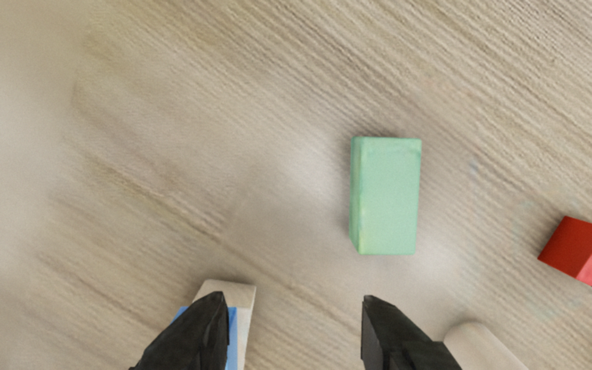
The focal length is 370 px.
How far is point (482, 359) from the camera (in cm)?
18.6
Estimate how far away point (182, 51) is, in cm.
19.4
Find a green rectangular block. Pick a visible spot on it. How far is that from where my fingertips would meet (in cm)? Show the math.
Where the fingertips would meet: at (295, 322), depth ~ 13.9 cm
Green rectangular block: at (396, 161), depth ~ 17.4 cm
Forward = object depth - fingertip depth = 17.4 - 13.9 = 3.5 cm
Right of the fingertips ~ 4.8 cm
Down from the fingertips ~ -6.4 cm
Straight-line distance = sqrt(forward**2 + right**2 + down**2) = sqrt(3.5**2 + 4.8**2 + (-6.4)**2) = 8.7 cm
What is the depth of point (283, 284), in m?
0.213
